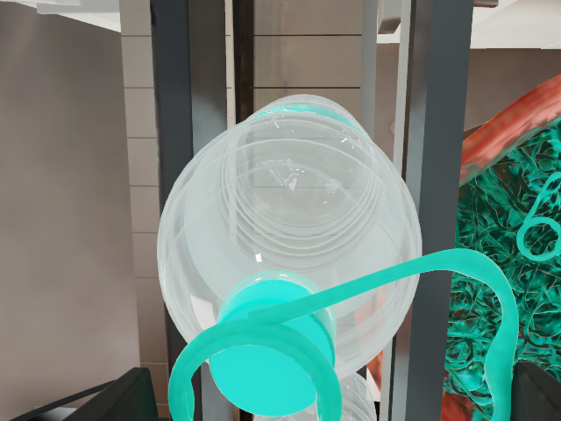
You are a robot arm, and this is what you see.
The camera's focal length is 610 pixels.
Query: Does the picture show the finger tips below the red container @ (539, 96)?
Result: yes
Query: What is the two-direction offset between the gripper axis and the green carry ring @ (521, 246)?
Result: right by 0.143 metres, down by 0.150 metres
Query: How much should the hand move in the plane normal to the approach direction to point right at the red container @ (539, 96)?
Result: right by 0.137 metres, down by 0.041 metres
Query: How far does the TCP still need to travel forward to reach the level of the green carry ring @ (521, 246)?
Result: 0.308 metres
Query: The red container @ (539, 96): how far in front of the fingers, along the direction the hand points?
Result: 0.319 metres
